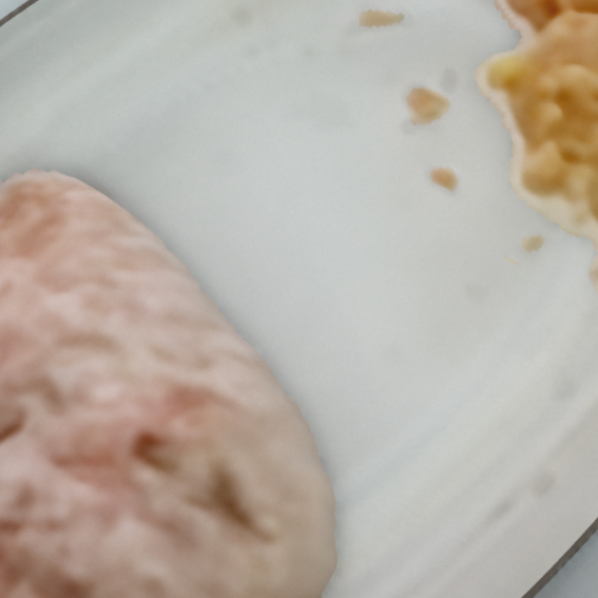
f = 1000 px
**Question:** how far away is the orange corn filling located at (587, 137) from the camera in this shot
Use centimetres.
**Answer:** 28.5 cm

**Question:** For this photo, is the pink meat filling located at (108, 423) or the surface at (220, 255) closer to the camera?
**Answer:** the pink meat filling located at (108, 423)

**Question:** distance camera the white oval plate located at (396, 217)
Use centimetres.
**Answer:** 27.9 cm

